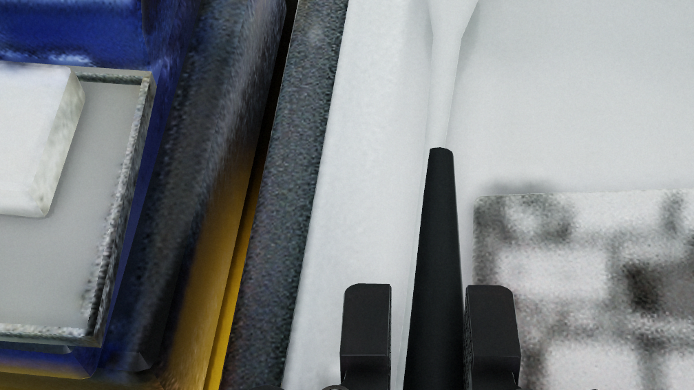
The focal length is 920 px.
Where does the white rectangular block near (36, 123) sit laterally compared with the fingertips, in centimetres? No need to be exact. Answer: left: 8
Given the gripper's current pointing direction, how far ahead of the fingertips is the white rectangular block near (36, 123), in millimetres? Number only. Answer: 46
